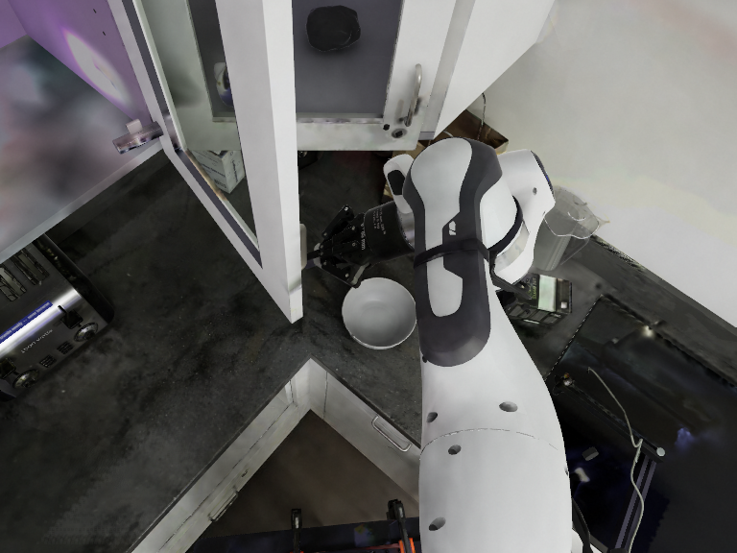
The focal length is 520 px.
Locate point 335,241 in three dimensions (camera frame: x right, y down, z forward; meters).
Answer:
(-0.046, -0.049, 0.728)

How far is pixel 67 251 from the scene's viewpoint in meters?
1.237

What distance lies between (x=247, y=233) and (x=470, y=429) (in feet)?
1.451

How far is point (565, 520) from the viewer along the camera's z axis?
34.4cm

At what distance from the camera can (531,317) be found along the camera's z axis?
1244 mm

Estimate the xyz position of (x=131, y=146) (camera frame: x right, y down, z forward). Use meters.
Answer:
(-0.331, -0.182, 0.733)

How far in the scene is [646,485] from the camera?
1.027 meters

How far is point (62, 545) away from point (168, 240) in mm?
667

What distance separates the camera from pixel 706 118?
3.049 ft

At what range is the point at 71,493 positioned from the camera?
39.88 inches

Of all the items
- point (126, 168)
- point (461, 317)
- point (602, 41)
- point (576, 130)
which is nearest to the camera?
point (461, 317)

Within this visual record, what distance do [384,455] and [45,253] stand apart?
1061mm

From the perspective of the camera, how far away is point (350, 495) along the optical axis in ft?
6.100

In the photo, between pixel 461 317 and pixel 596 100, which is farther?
pixel 596 100

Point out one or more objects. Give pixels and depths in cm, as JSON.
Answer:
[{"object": "cabinet door", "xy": [201, 60], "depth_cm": 47.4}, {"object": "clear plastic pitcher", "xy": [569, 209], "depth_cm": 120.9}, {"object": "white bowl", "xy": [378, 309], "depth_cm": 124.6}]

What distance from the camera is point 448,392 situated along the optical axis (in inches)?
15.54

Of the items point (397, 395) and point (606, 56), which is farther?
point (397, 395)

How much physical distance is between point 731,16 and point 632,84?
18.6cm
